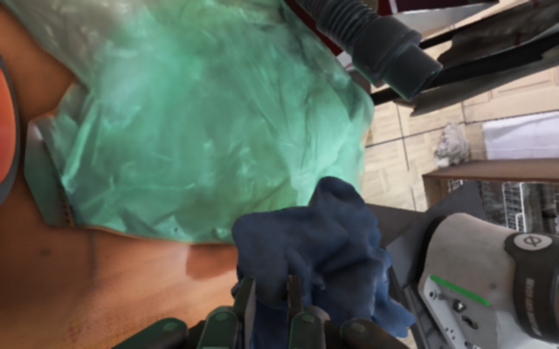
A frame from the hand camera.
the vacuum hose @ <389, 63> camera range:
244mm.
the spot at pixel <163, 3> camera range:
259mm.
the spot at pixel <293, 263> camera range:
158mm.
the spot at pixel <258, 256> camera range:
166mm.
the spot at pixel <249, 65> camera range:
299mm.
the spot at pixel <263, 39> camera range:
297mm.
line length the vacuum hose @ <389, 63> to the spot at pixel <258, 256>:
197mm.
